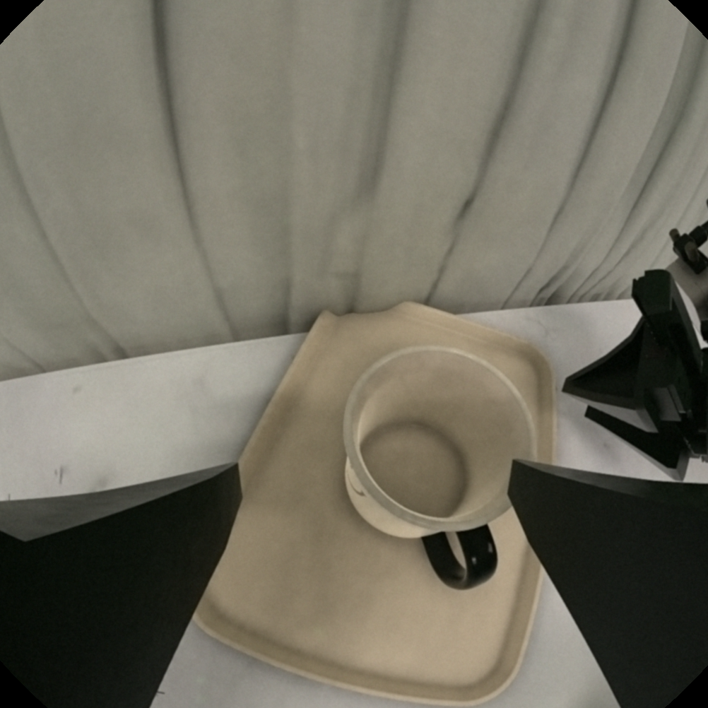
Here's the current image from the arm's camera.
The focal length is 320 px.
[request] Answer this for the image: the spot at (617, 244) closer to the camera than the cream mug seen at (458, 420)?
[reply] No
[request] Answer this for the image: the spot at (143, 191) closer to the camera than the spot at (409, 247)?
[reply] Yes
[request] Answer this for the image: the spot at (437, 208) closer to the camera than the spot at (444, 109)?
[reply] No
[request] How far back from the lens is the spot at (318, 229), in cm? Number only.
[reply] 18.0
